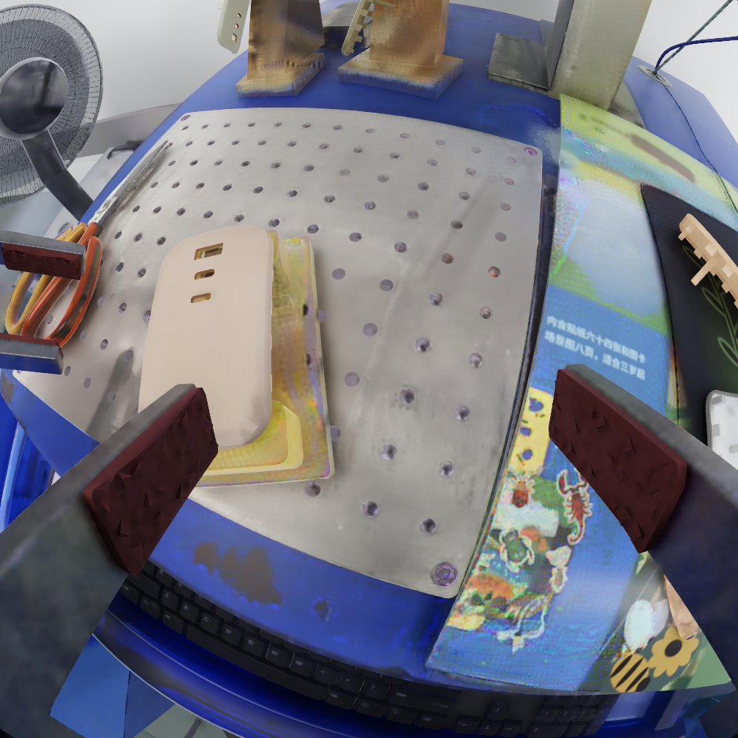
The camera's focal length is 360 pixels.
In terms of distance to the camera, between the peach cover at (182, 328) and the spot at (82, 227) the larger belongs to the spot at (82, 227).
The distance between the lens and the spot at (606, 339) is 14.8 centimetres.
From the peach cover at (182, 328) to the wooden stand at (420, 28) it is 30.8 centimetres.
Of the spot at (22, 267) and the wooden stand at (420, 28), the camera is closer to the spot at (22, 267).
